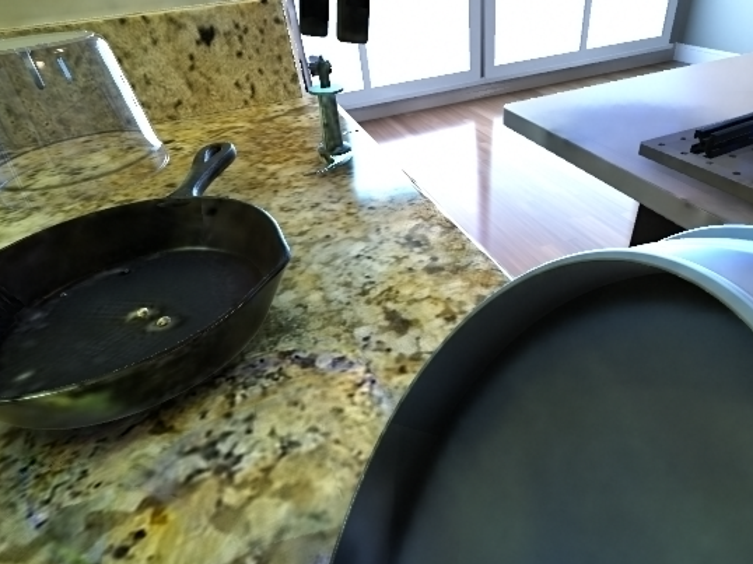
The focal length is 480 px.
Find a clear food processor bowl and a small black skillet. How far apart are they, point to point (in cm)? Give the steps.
Clear food processor bowl: at (79, 111), depth ≈ 35.2 cm
Small black skillet: at (111, 277), depth ≈ 27.2 cm
Gap across the image ≈ 14.8 cm
Depth gap = 35.2 − 27.2 = 8.0 cm
Total distance = √(gap across the image² + depth gap²) = √(14.8² + 8.0²) = 16.8 cm
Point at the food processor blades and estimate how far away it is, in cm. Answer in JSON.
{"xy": [333, 154], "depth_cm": 38.8}
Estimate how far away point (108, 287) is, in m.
0.26
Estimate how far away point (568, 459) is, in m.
0.08
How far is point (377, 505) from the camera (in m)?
0.12
